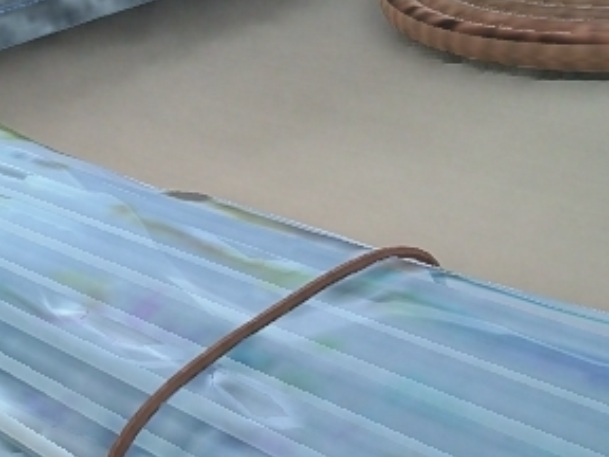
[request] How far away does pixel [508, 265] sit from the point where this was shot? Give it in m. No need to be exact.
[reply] 0.19 m.
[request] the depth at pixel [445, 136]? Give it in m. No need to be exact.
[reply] 0.24 m.
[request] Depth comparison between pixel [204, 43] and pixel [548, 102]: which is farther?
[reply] Pixel [204, 43].
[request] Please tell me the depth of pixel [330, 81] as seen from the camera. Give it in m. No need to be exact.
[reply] 0.28 m.
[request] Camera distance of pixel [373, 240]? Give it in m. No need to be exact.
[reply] 0.21 m.
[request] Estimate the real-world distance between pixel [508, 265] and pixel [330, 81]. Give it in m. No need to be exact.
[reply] 0.09 m.
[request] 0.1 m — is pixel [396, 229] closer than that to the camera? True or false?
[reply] False.
